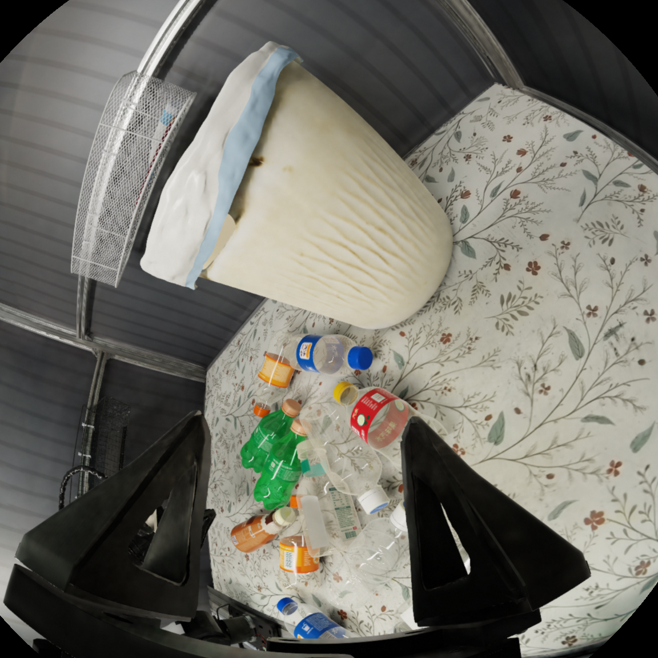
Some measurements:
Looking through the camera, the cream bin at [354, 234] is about 24 cm away.
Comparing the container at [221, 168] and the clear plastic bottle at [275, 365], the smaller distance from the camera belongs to the container.
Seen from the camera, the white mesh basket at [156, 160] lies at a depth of 30 cm.
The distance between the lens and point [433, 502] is 8 cm.
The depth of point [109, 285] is 60 cm.
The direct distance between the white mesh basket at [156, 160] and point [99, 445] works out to 77 cm.
